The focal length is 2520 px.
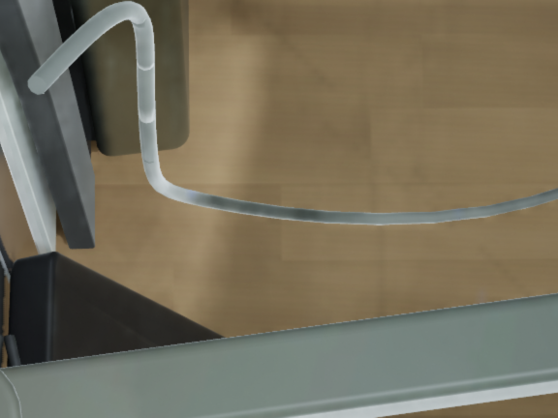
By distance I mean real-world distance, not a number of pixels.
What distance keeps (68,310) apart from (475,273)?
550 mm

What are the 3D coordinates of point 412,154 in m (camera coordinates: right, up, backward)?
(0.108, 0.044, -2.040)

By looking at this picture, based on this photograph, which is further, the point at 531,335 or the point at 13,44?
the point at 13,44

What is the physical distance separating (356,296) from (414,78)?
19.0 centimetres

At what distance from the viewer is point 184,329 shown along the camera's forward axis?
1.761 m

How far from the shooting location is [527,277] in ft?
6.599

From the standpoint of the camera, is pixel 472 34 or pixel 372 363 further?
pixel 472 34

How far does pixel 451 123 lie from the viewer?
2.047 meters

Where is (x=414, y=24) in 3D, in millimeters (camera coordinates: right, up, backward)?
(111, 152, -2070)

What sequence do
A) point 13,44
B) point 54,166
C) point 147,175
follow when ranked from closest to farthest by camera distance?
point 147,175
point 13,44
point 54,166

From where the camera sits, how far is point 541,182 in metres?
2.033

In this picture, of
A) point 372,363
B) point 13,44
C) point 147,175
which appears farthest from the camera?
point 13,44

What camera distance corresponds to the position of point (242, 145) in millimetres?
2041

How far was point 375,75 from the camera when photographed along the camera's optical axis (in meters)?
2.058

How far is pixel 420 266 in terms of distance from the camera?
2014mm

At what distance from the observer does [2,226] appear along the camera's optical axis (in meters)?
1.481

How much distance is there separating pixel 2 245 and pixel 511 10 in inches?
27.99

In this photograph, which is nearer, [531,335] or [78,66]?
[531,335]

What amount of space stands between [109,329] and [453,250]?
480 mm

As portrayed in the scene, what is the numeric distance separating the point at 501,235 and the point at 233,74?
255 mm

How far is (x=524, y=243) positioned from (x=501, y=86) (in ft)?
0.438

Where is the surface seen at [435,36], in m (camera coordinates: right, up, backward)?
(0.129, 0.142, -2.067)

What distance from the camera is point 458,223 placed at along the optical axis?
2.023 metres
